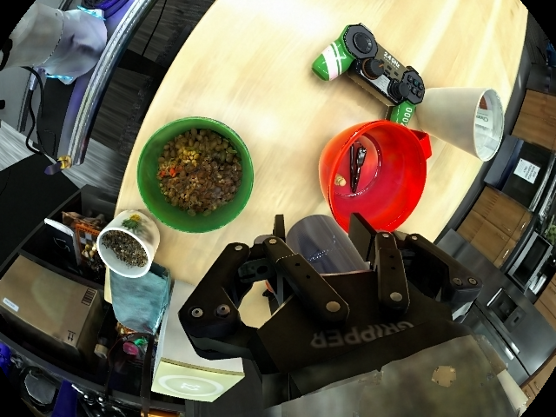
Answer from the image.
(1) How far is it from the white cup at 441,111 over to the surface at 361,178?
Options: 252 mm | 155 mm
Solution: 155 mm
(2) Is the green bowl at 214,222 farther from the camera than the surface at 361,178, or is it the other way around?
Options: the surface at 361,178 | the green bowl at 214,222
Solution: the surface at 361,178
(3) Judging from the image, how far is the surface at 373,326 from the green bowl at 214,222?
Options: 60 mm | 33 mm | 109 mm | 199 mm
Solution: 199 mm
(4) Is the white cup at 441,111 nearer than 400 mm to the camera or not?
Options: Yes | No
Solution: Yes
(5) Does the gap between the lens and the small white bowl at 126,221 exceed 300 mm?
Options: Yes | No
Solution: No
(6) Looking at this photo, what's the depth of the surface at 284,102?
Options: 454 mm | 241 mm
Solution: 241 mm
(7) From the small white bowl at 126,221, how far is the red bowl at 400,150?
Options: 364 mm | 543 mm | 244 mm | 809 mm
Solution: 364 mm
(8) The surface at 199,286 and the surface at 408,146: distance?
Options: 271 mm | 491 mm
Solution: 271 mm
